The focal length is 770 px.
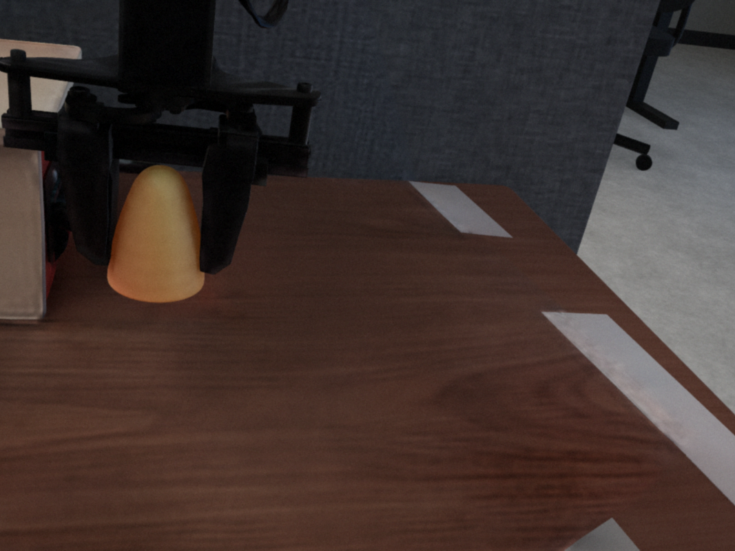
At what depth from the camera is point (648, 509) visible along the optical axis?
32.2 centimetres

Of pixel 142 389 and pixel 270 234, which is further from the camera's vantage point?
pixel 270 234

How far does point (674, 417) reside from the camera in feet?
1.253

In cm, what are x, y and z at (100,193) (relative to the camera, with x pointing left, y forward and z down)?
(8.8, 25.1, -2.7)

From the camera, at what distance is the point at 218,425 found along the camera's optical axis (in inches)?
12.70

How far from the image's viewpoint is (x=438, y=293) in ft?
1.491

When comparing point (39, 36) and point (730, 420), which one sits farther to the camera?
point (39, 36)

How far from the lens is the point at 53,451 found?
11.59 inches

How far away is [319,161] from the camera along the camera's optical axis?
588mm

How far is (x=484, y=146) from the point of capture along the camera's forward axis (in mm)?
616

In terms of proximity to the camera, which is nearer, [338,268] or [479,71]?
[338,268]

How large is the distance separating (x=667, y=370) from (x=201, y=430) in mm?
252

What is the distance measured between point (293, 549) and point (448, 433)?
0.322 feet

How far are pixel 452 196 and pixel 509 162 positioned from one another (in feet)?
0.232

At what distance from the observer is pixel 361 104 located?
1.880 ft

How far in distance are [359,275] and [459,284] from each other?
2.42 inches

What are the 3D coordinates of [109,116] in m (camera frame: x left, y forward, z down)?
(0.080, 0.236, -0.049)
